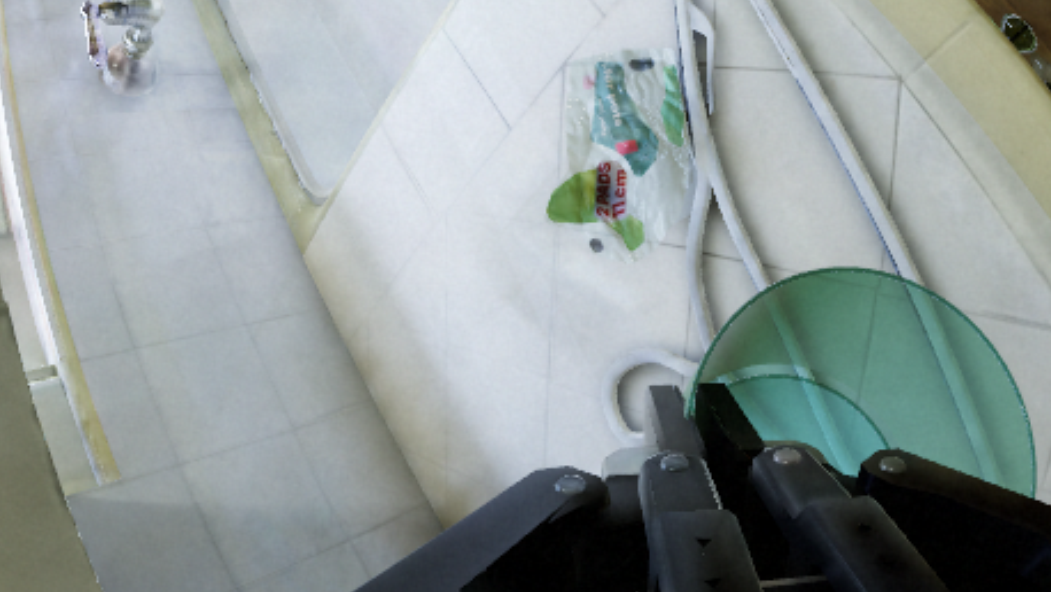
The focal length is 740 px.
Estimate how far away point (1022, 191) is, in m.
0.295
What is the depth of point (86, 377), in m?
0.499
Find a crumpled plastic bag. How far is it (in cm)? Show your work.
Pixel: (613, 182)
Endpoints: (610, 259), (646, 48)
Size in pixels = √((646 − 610)² + (259 − 48)²) = 214 px
True size ≈ 12.6 cm
Depth = focal length × true size / size in pixels = 740 × 12.6 / 214 = 43.6 cm
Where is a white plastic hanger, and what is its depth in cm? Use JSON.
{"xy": [779, 30], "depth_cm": 35.4}
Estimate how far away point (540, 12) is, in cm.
46.0
